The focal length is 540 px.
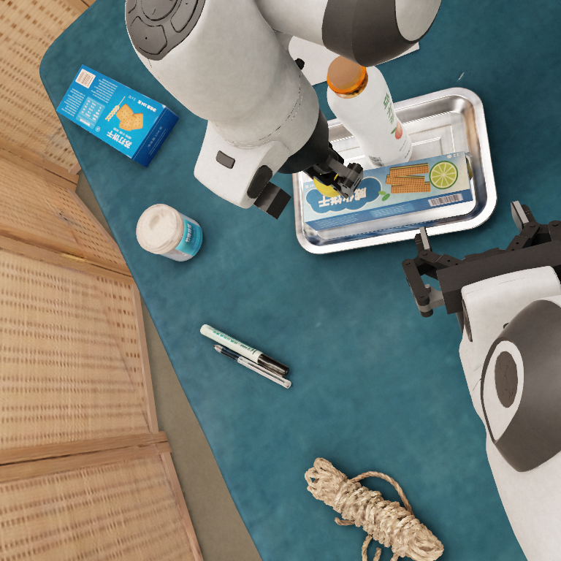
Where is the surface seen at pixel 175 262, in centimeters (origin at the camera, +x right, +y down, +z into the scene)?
(-16.4, -2.8, 84.4)

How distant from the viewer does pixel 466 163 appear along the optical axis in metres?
0.640

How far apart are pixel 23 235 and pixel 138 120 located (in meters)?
0.641

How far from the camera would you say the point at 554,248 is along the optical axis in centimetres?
39.4

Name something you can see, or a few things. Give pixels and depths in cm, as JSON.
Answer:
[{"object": "clear jar", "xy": [187, 242], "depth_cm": 79.6}, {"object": "blue cookie box", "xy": [384, 185], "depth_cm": 67.6}]

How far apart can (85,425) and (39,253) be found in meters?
0.453

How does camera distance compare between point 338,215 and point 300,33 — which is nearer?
point 300,33

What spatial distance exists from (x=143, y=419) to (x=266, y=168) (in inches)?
50.01

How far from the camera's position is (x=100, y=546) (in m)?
1.224

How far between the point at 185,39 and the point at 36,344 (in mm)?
1136

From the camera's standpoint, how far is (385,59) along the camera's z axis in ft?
1.248

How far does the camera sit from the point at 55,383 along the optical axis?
1.317 m

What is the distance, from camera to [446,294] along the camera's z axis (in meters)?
0.405

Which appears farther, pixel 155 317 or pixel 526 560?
pixel 155 317

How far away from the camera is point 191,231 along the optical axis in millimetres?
801

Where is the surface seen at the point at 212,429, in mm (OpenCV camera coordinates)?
(-95, 210, 764)

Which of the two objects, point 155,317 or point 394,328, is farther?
point 155,317

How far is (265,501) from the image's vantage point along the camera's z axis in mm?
713
